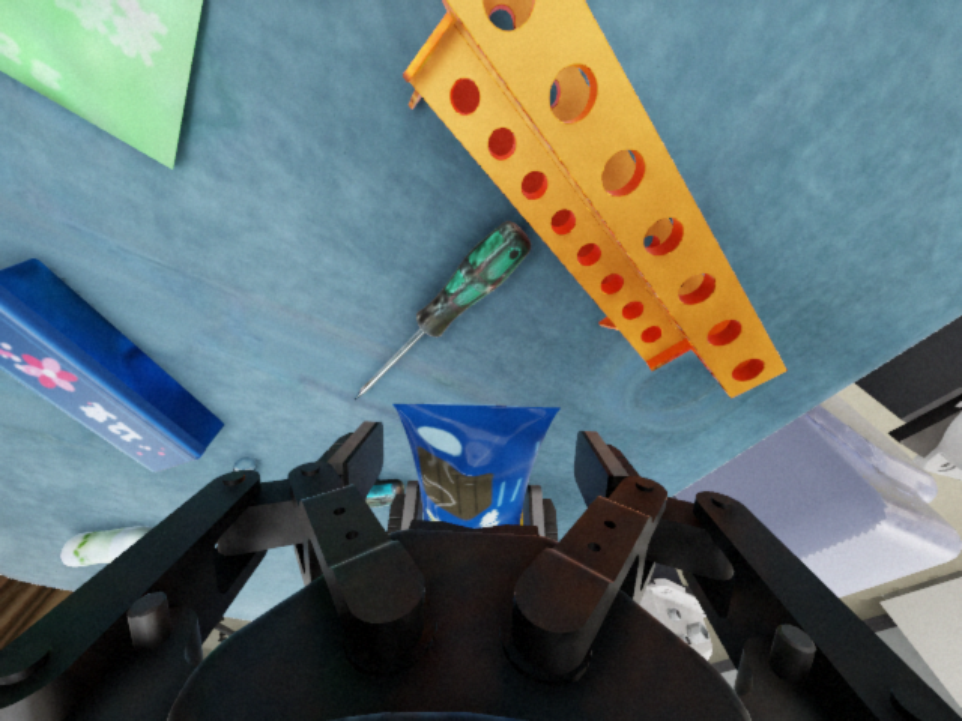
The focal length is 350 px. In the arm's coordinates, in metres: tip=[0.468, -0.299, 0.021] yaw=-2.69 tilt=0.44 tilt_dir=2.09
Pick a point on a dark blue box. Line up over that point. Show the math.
Dark blue box: at (51, 308)
Going straight down, the gripper lands at: (479, 425)
Error right in the picture: about -0.269 m
Error up in the picture: about 0.004 m
Picture right, in the arm's axes = (cos(yaw), sin(yaw)) = (cos(-2.69), sin(-2.69)) = (-0.900, -0.436)
Picture up, in the arm's axes = (-sin(yaw), cos(yaw)) = (0.436, -0.900)
Move = error right * picture right + error up * picture up = -0.269 * (-0.900, -0.436) + 0.004 * (0.436, -0.900) = (0.244, 0.114) m
Target = tip + move = (0.468, -0.299) + (0.244, 0.114) = (0.712, -0.185) m
Length of the move = sqrt(0.244^2 + 0.114^2) = 0.269 m
Already lined up (within 0.02 m)? 0.269 >= 0.02, so no
